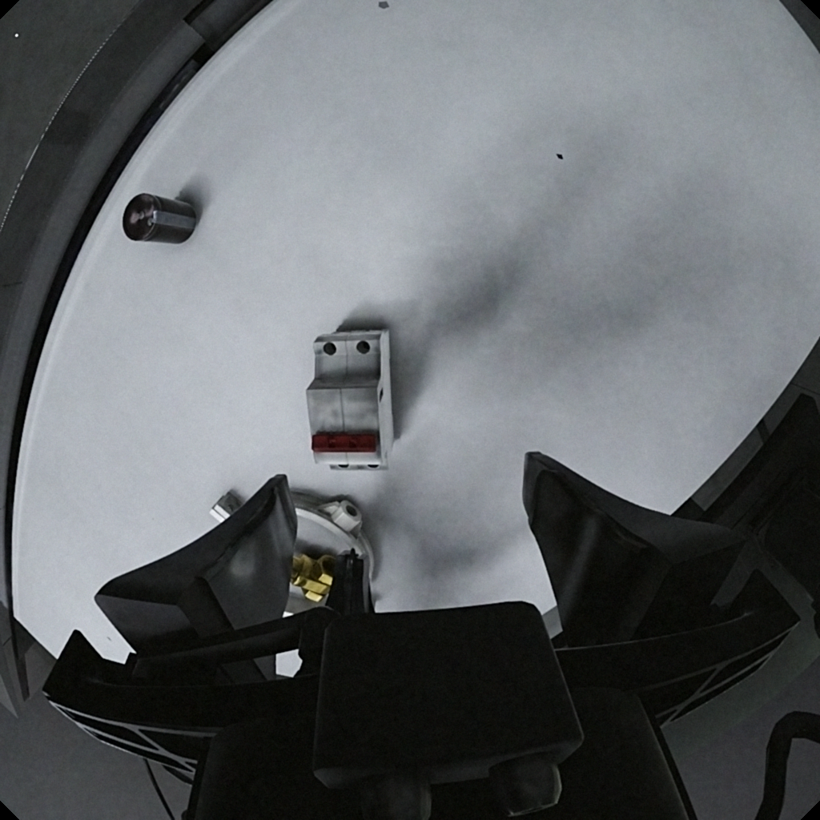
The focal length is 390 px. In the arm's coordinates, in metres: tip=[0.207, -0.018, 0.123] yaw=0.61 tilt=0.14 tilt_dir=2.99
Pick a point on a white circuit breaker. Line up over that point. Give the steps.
White circuit breaker: at (365, 441)
Where the gripper would land: (417, 388)
Error right in the image ≈ -0.023 m
Error up in the image ≈ -0.005 m
Image right, in the arm's axes = (cos(yaw), sin(yaw)) = (cos(0.61), sin(0.61)) = (0.820, 0.573)
Image up, in the arm's axes = (-sin(yaw), cos(yaw)) = (-0.573, 0.820)
Move = error right × image right + error up × image up = -0.023 × (0.820, 0.573) + (-0.005) × (-0.573, 0.820) = (-0.016, -0.017) m
Goal = tip + move = (0.207, -0.018) + (-0.016, -0.017) = (0.191, -0.035) m
Distance to move = √((-0.016)² + (-0.017)²) = 0.023 m
Lined up already (within 0.02 m)? 0.023 ≥ 0.02, so no
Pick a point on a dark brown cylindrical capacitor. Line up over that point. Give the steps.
Dark brown cylindrical capacitor: at (152, 221)
Where the gripper would land: (417, 388)
Error right in the image ≈ -0.144 m
Error up in the image ≈ 0.119 m
Image right, in the arm's axes = (cos(yaw), sin(yaw)) = (cos(0.61), sin(0.61)) = (0.820, 0.573)
Image up, in the arm's axes = (-sin(yaw), cos(yaw)) = (-0.573, 0.820)
Move = error right × image right + error up × image up = -0.144 × (0.820, 0.573) + 0.119 × (-0.573, 0.820) = (-0.186, 0.015) m
Goal = tip + move = (0.207, -0.018) + (-0.186, 0.015) = (0.021, -0.003) m
Distance to move = √((-0.186)² + 0.015²) = 0.187 m
Lined up already (within 0.02 m)? 0.187 ≥ 0.02, so no
